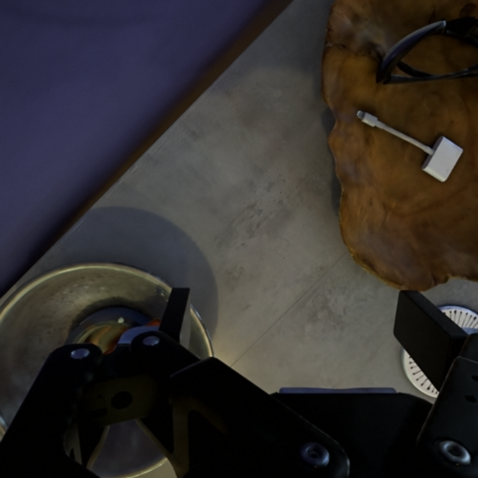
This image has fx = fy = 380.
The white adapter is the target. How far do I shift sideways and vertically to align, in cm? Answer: right 19 and up 4
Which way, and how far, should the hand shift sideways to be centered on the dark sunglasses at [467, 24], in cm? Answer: right 18
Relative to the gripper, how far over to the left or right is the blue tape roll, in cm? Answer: left 15
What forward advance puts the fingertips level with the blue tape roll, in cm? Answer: 19
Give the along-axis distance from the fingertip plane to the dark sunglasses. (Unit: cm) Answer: 21
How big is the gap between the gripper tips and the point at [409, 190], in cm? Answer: 28
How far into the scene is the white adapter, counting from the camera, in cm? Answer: 38
